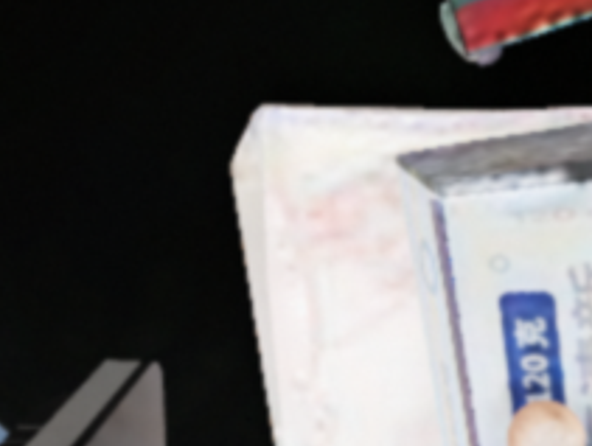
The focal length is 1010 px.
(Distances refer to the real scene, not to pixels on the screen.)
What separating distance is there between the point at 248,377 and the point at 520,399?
0.087 metres

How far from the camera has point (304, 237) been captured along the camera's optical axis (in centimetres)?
26.2

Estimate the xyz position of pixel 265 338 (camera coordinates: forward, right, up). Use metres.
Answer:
(0.276, -0.008, -0.031)

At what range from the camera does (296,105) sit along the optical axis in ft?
0.859

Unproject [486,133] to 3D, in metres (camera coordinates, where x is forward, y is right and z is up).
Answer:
(0.249, 0.048, 0.022)

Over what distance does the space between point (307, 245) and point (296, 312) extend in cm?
1.9

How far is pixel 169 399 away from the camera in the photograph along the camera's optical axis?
29.0 centimetres

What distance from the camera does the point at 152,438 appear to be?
0.145 meters

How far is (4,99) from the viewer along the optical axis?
0.890ft

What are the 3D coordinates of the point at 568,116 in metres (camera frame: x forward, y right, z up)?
(0.245, 0.067, 0.027)

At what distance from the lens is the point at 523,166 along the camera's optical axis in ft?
0.696

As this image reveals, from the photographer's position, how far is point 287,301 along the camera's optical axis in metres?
0.268

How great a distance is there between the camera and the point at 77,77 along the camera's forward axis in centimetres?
26.7

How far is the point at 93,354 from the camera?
28.9 centimetres
